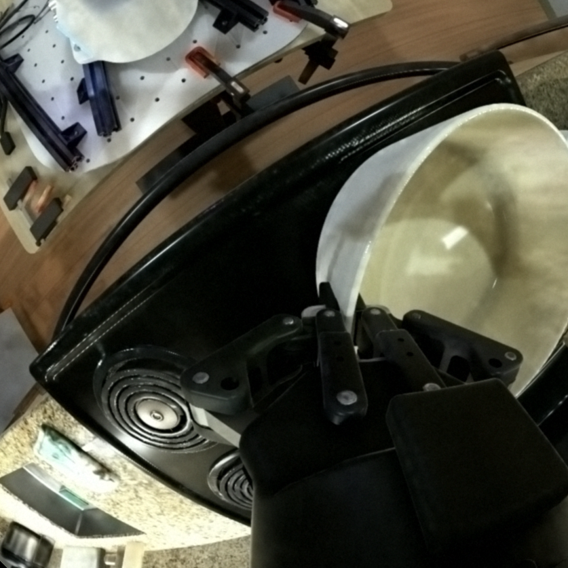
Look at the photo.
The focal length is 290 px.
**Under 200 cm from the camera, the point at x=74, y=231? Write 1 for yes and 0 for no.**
1

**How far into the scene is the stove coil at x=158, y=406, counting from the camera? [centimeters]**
30.7 cm

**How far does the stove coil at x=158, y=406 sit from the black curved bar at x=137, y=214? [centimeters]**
22.8 cm

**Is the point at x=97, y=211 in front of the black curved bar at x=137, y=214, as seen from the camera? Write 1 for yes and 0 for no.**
0

